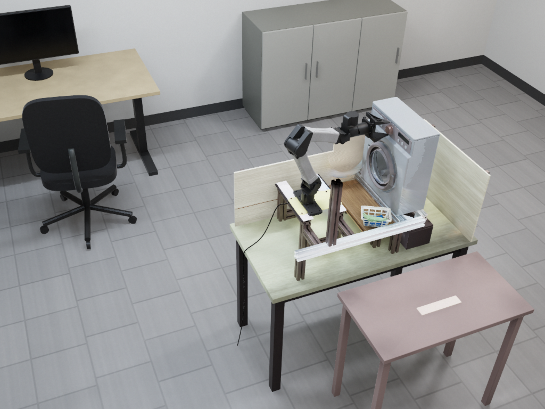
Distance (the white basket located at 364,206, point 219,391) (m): 1.25
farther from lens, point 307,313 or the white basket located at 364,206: point 307,313
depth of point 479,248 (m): 4.36
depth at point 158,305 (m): 3.88
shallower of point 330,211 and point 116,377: point 330,211
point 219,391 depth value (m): 3.41
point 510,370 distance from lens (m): 3.56
